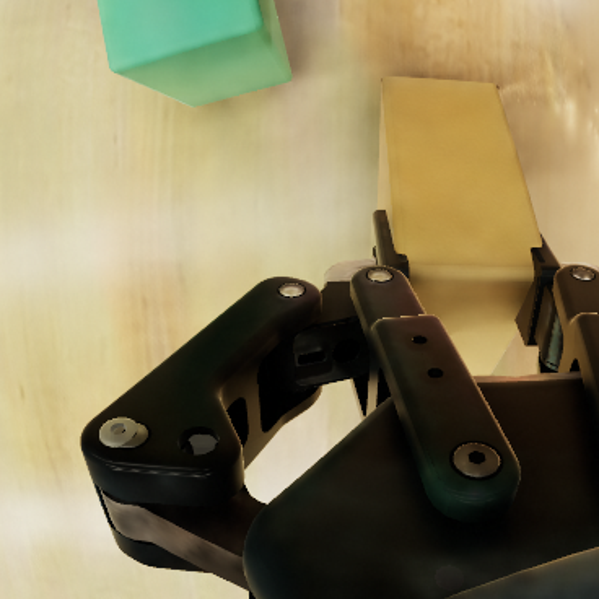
Question: distance camera the triangle block @ (437, 181)
(Unit: centimeters) A rough figure will do. Tell me briefly.
Answer: It's roughly 15 cm from the lens.

Question: For point (467, 157) and point (121, 502), how much farther from the camera is the first in centimeters? A rough figure will do. Tell me briefly.
Answer: Roughly 7 cm farther from the camera.

Question: Let me check the distance from point (467, 157) to point (440, 552). (Unit: centimeters) A rough figure will do. Tell me briefly.
Answer: They're about 11 cm apart.

Question: What distance separates point (163, 272) from the camera in centimeters? A rough figure will do. Tell me briefly.
Answer: That's 21 cm.

